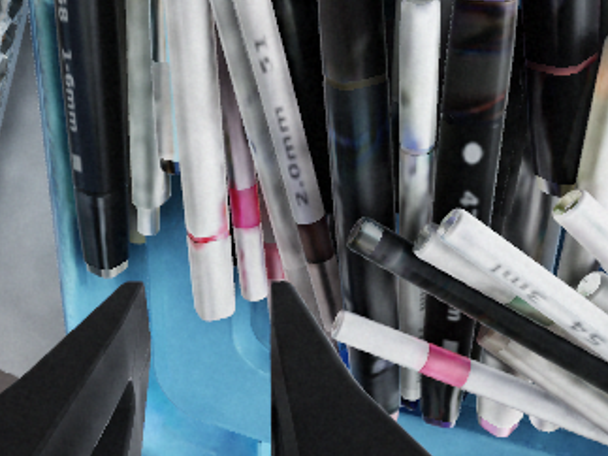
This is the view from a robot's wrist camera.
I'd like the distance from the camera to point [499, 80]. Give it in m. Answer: Approximately 0.152 m
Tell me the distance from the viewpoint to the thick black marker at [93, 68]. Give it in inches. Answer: Approximately 8.1 in
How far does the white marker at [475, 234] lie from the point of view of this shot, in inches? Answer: Approximately 6.4 in
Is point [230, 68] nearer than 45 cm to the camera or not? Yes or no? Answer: Yes
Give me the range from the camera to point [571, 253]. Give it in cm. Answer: Approximately 17.7 cm
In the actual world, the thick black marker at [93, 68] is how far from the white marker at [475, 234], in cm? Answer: Approximately 12.4 cm
